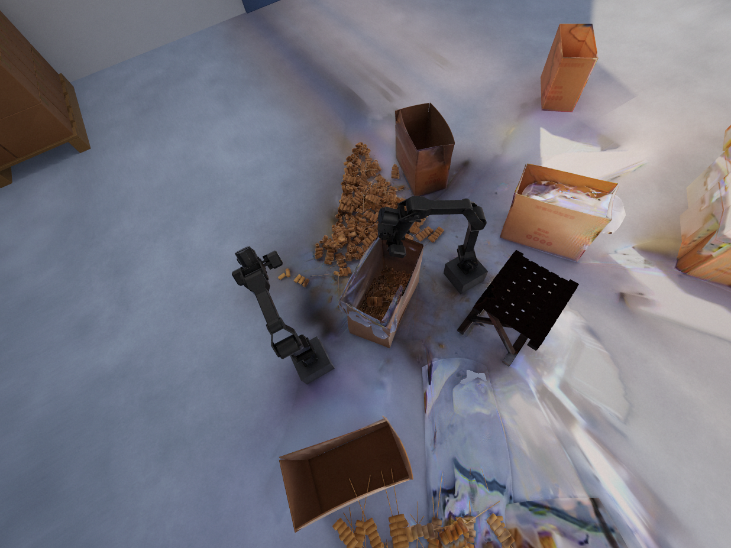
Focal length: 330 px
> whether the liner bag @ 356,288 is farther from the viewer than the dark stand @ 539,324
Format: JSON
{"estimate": true}
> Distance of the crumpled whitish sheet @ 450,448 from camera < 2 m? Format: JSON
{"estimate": true}
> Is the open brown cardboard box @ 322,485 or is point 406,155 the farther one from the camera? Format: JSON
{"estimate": "point 406,155"}
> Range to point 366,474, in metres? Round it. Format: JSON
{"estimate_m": 1.3}
